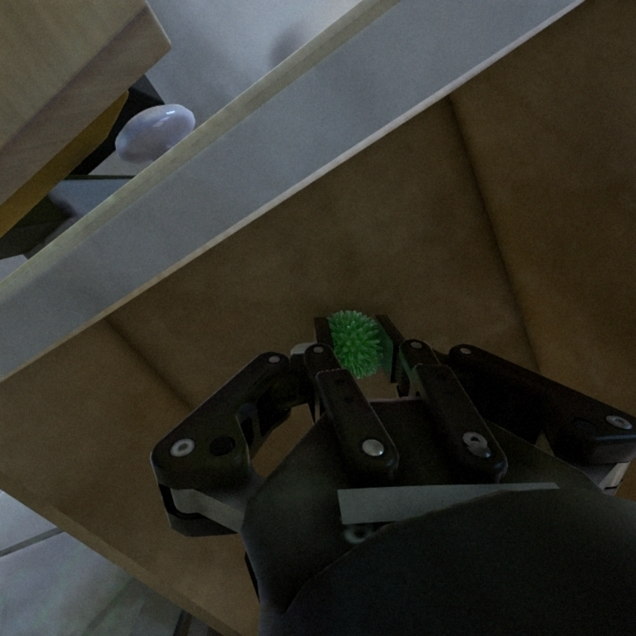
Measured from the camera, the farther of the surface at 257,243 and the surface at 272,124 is the surface at 257,243.
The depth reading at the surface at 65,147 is 178 millimeters.
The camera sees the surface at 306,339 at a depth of 204 millimeters.
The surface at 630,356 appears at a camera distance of 113 millimeters.
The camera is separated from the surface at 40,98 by 122 millimeters.
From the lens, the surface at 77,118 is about 139 millimeters away.
